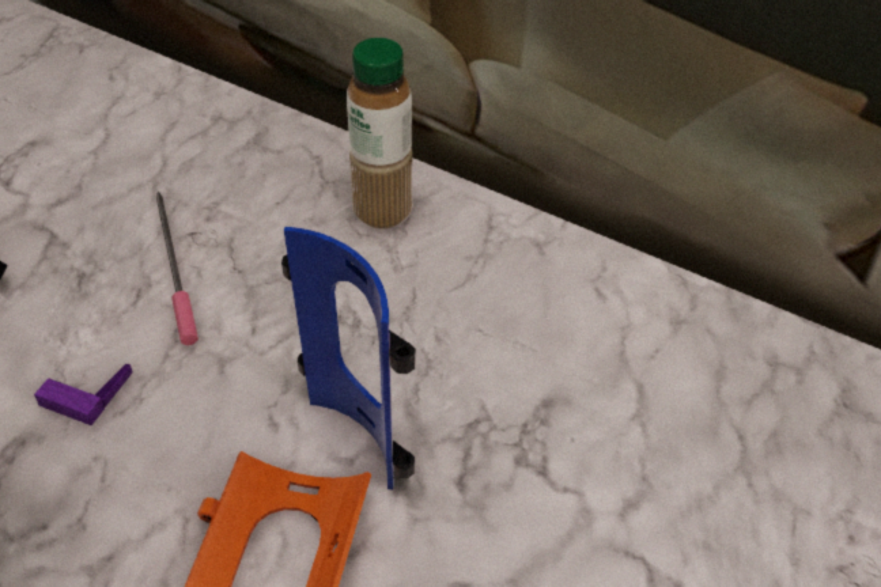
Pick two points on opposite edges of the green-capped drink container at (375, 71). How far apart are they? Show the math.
True size ≈ 5.1 cm
Opposite edges: (349, 134), (411, 133)
Apparent size = √((411 - 349)² + (134 - 133)²) = 62 px
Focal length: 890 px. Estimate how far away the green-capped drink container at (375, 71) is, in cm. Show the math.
Depth = focal length × true size / apparent size = 890 × 5.1 / 62 = 73.2 cm
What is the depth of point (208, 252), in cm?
78.9
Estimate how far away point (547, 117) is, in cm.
99.0
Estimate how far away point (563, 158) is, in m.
1.012
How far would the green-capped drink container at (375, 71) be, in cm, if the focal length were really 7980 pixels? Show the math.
Depth = focal length × true size / apparent size = 7980 × 5.1 / 62 = 656.4 cm
